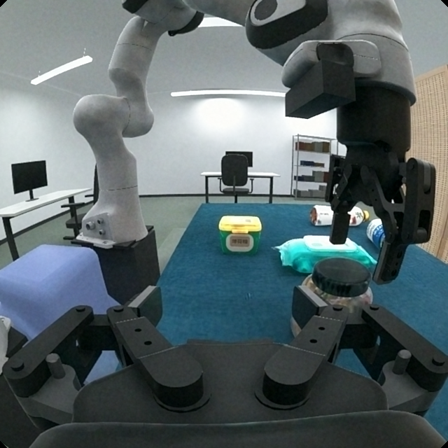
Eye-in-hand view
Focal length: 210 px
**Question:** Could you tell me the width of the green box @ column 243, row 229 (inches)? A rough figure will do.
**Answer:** 3

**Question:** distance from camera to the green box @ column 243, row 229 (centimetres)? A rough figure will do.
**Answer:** 44

